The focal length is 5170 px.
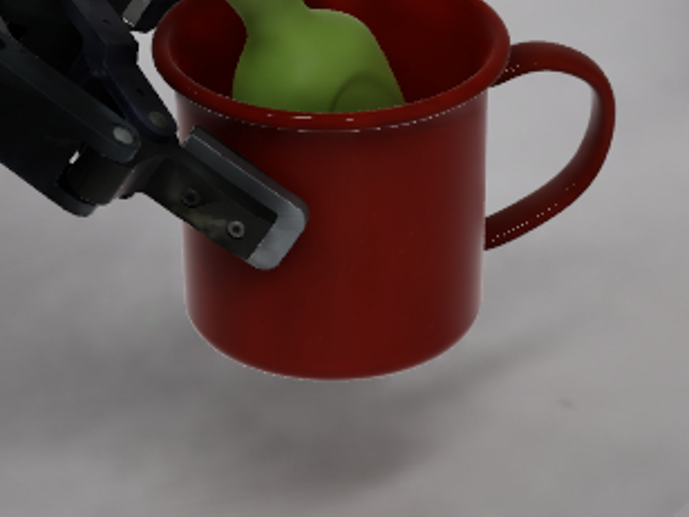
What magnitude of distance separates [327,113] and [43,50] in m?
0.08

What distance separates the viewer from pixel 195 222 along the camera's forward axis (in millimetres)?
1291

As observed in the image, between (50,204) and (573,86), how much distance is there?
173 mm

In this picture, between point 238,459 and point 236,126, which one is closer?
point 236,126

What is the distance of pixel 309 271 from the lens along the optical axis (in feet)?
4.28

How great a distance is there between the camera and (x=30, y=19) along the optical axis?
129.4 centimetres

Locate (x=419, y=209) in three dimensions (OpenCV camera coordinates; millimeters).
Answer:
(19, -12, 1303)

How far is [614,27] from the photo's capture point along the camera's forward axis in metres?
1.63

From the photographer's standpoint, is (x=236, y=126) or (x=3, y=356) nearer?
(x=236, y=126)

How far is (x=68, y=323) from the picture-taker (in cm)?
148.2

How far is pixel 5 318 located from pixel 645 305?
184 mm

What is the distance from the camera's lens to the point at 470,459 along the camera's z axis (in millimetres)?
1416

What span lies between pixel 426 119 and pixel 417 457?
15.6cm

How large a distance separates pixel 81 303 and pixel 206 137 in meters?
0.21

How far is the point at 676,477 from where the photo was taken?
1.41m

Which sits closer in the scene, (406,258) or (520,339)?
(406,258)

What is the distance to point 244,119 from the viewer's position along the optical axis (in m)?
1.28

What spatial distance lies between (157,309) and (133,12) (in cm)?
18.9

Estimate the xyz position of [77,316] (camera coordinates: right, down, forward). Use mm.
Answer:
(-77, 17, 1485)

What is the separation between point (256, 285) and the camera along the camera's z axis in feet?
4.30

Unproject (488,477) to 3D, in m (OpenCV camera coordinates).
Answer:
(0.039, 0.060, 1.408)
